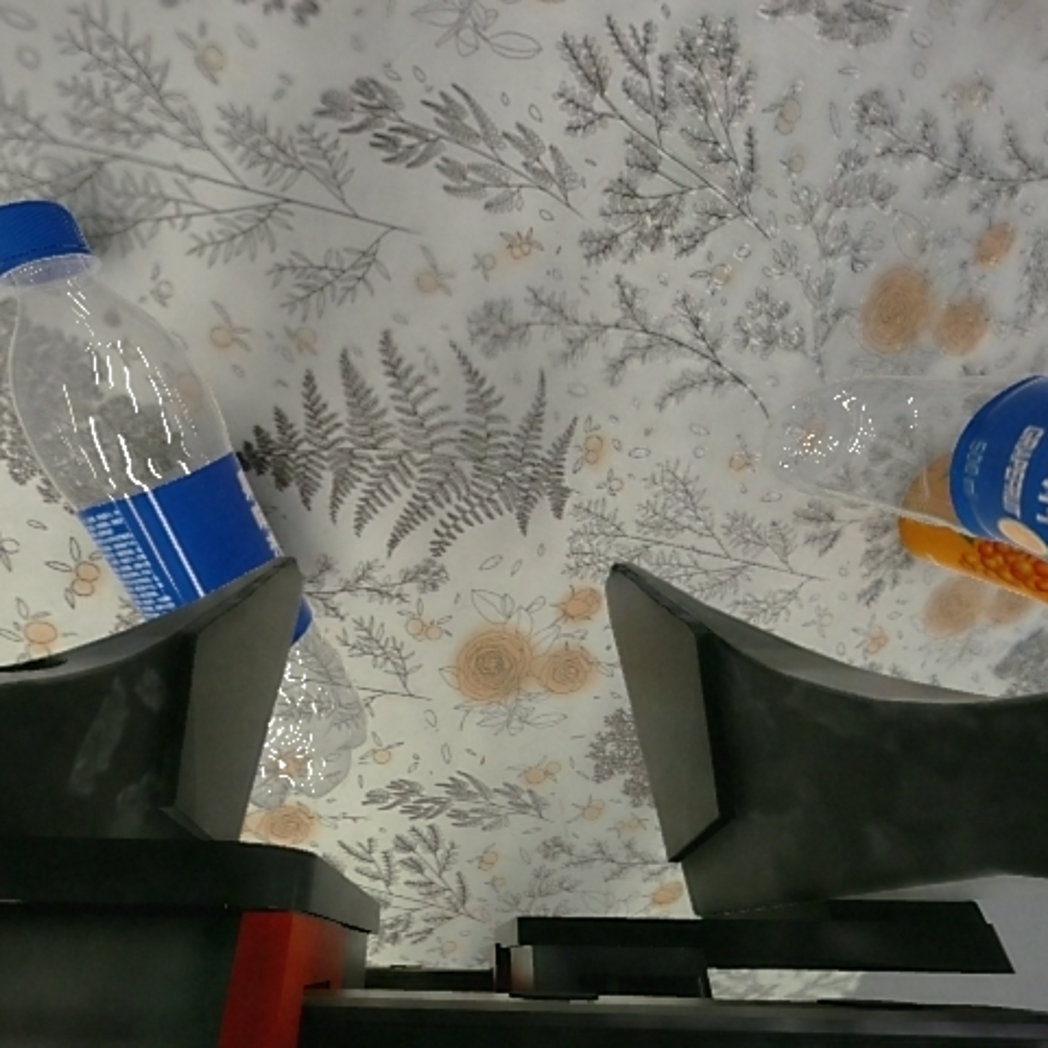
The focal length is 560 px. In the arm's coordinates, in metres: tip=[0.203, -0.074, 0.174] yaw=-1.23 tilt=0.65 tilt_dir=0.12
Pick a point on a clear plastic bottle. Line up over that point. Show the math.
Clear plastic bottle: at (156, 518)
Where the gripper would land: (407, 470)
Error right in the picture: about -0.090 m
Error up in the picture: about -0.003 m
Picture right, in the arm's axes = (cos(yaw), sin(yaw)) = (cos(-1.23), sin(-1.23)) = (0.334, -0.942)
Picture up, in the arm's axes = (-sin(yaw), cos(yaw)) = (0.942, 0.334)
Move = error right * picture right + error up * picture up = -0.090 * (0.334, -0.942) + (-0.003) * (0.942, 0.334) = (-0.033, 0.084) m
New position = tip + move = (0.203, -0.074) + (-0.033, 0.084) = (0.170, 0.010) m
Length of the move = sqrt((-0.033)^2 + 0.084^2) = 0.090 m
Lined up to begin with (within 0.02 m)? 0.090 >= 0.02, so no
